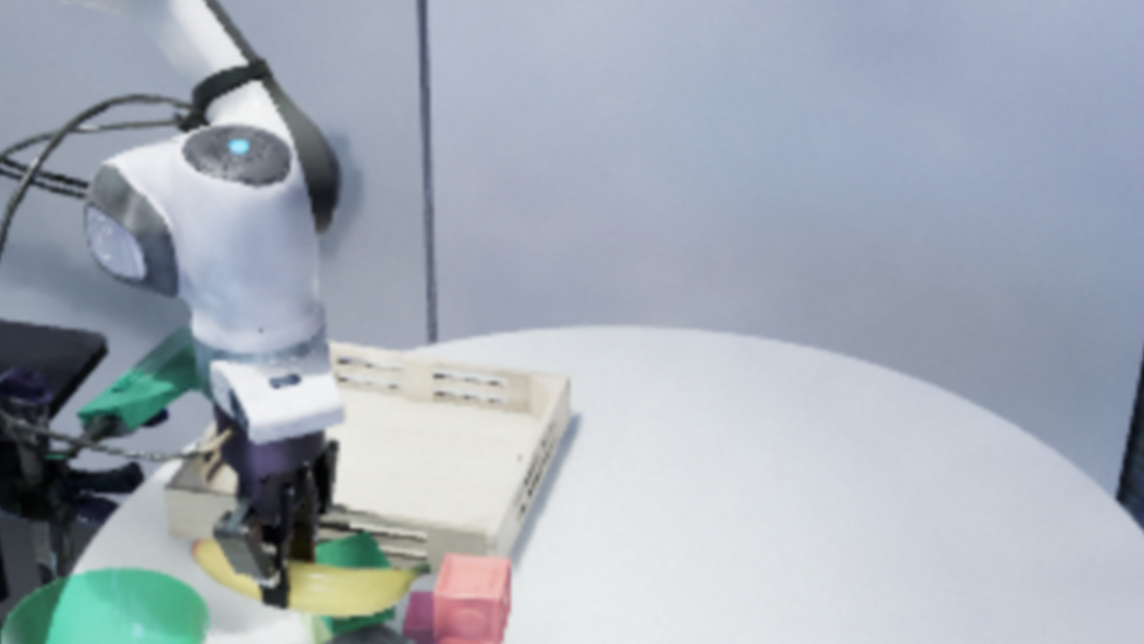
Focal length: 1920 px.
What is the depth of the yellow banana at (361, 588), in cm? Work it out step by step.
Actual size ≈ 8.5 cm
Endpoints: (290, 587), (408, 590)
Size in pixels = √((408 - 290)² + (590 - 587)²) = 118 px
Distance from the camera = focal length · actual size / size in pixels = 1920 · 8.5 / 118 = 138.3 cm
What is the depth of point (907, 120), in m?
2.459
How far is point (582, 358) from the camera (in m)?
2.044
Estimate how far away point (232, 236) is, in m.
1.232
